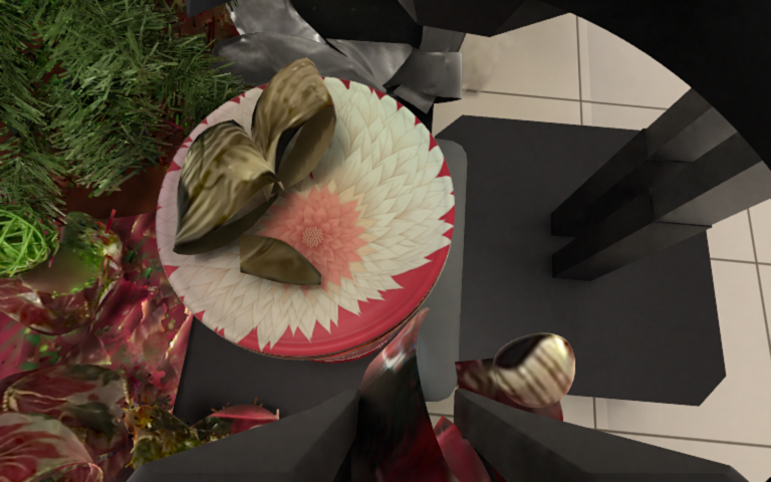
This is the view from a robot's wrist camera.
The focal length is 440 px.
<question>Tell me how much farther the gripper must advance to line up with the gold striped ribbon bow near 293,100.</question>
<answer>around 106 mm</answer>
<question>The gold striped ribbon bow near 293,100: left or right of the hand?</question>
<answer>left</answer>
